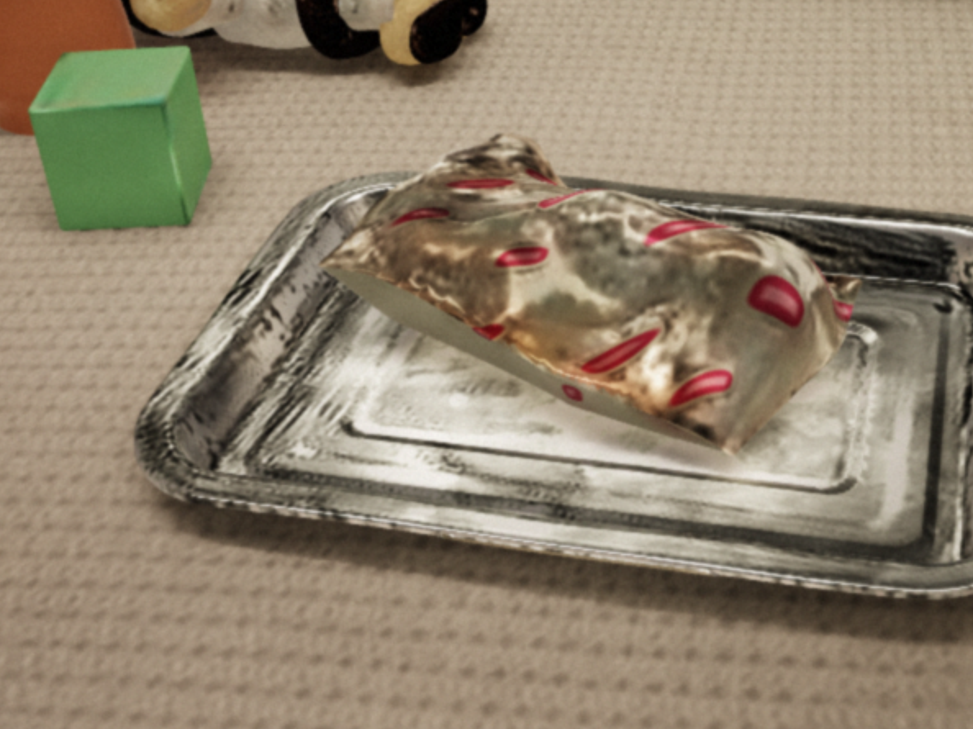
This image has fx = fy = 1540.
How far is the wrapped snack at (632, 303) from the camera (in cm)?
48.9
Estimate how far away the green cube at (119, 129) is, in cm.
59.7
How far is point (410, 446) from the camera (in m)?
0.46
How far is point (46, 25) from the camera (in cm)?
61.9
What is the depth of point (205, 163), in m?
0.60
